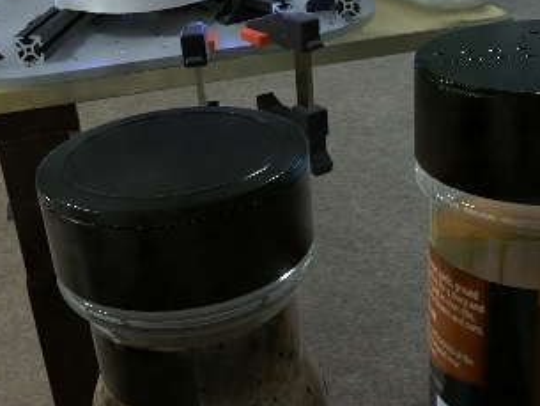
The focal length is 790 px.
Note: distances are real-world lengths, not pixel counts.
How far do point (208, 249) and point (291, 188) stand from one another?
0.019 m

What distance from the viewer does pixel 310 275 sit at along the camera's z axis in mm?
1629

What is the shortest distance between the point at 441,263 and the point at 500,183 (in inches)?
1.22

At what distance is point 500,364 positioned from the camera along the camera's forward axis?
0.175m

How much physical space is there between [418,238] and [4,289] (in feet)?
2.927

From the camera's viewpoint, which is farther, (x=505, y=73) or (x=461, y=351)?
(x=461, y=351)

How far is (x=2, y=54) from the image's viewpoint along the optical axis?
74.0 centimetres

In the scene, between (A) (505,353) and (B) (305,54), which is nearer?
(A) (505,353)

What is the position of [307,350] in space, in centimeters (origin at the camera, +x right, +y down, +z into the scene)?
(0.8, 3.2, 17.3)

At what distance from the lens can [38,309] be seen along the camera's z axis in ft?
2.721

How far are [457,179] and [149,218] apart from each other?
2.59 inches

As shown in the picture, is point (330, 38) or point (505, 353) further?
point (330, 38)

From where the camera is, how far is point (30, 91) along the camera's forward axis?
67.8 centimetres

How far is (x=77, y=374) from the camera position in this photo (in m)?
0.878

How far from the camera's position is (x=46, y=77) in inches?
26.62

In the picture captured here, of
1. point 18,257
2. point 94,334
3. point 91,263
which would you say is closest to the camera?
point 91,263

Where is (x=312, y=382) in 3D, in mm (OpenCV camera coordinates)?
(9, 38, 168)

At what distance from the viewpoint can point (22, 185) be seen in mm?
769

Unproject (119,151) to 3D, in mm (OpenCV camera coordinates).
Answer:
(-29, -10, 152)

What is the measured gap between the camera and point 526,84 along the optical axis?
14.8 centimetres

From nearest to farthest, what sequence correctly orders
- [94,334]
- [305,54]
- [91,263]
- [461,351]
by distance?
[91,263] < [94,334] < [461,351] < [305,54]

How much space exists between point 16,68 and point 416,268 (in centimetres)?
109.1
